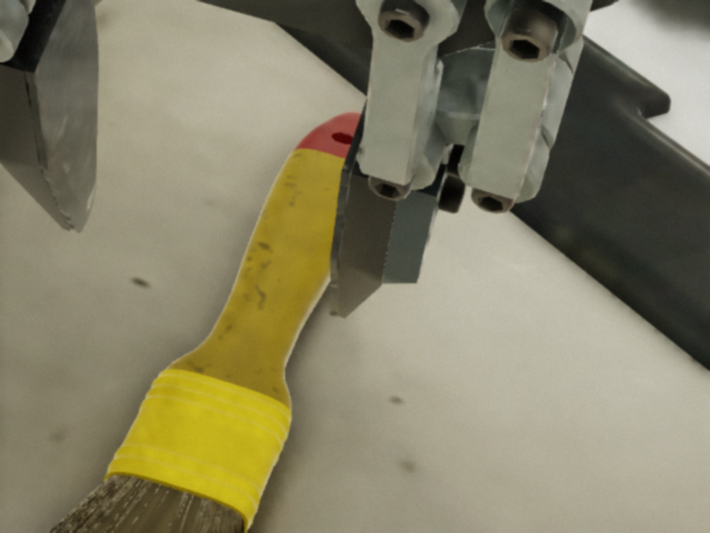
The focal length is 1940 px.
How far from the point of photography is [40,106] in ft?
0.835

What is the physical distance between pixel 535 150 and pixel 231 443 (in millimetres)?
132

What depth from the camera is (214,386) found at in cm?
35.7

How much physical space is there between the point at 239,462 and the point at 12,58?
11.5cm

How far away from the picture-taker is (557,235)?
44.1cm

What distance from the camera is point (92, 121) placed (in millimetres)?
288

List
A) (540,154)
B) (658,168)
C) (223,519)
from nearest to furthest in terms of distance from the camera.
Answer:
(540,154), (223,519), (658,168)

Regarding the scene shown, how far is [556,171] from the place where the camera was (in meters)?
0.458

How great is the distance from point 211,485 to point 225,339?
0.142 feet

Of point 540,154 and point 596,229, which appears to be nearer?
point 540,154

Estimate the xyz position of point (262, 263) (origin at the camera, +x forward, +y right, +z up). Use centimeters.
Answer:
(39.4, -1.9, 0.1)

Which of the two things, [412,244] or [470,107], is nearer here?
[470,107]

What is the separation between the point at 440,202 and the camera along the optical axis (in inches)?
10.24

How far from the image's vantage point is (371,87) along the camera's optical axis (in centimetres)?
20.9

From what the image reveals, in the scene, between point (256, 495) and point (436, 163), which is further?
point (256, 495)

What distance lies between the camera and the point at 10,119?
10.21 inches

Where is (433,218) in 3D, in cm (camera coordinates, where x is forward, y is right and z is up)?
(25.3, 1.0, 0.6)

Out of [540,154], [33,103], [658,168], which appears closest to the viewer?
[540,154]

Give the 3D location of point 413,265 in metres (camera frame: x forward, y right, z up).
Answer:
(0.262, 0.008, 0.000)

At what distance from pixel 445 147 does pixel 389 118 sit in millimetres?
28

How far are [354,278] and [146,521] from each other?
73 mm

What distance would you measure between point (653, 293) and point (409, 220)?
186 millimetres

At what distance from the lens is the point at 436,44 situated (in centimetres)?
19.8
